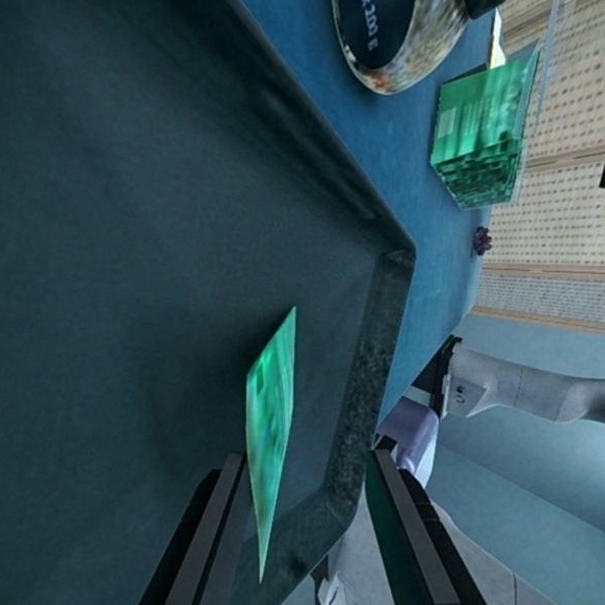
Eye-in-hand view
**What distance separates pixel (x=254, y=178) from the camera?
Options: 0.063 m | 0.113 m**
0.113 m

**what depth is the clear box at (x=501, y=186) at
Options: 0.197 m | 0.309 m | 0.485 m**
0.309 m

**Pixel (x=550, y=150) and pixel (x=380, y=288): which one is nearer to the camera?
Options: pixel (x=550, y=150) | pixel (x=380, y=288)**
pixel (x=380, y=288)

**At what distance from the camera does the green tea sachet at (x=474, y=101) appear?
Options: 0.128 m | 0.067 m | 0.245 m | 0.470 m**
0.245 m

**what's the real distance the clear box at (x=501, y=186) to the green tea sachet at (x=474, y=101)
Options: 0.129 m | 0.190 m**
0.129 m

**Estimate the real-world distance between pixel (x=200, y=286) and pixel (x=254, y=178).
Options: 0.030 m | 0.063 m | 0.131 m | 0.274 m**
0.063 m

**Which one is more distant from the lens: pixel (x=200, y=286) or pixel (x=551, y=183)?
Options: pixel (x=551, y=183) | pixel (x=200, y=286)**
pixel (x=551, y=183)

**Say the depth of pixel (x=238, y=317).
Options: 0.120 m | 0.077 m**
0.120 m

